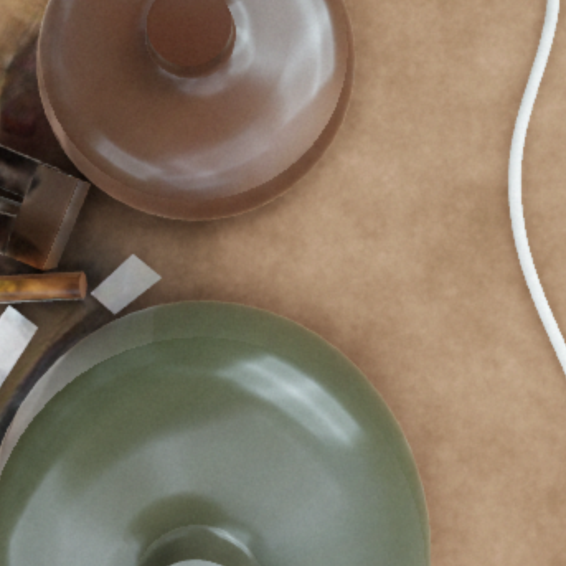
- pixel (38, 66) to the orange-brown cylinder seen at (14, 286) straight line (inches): 3.7
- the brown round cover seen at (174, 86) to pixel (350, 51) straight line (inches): 2.9
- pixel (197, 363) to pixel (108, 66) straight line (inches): 4.6
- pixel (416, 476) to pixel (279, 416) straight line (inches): 2.5
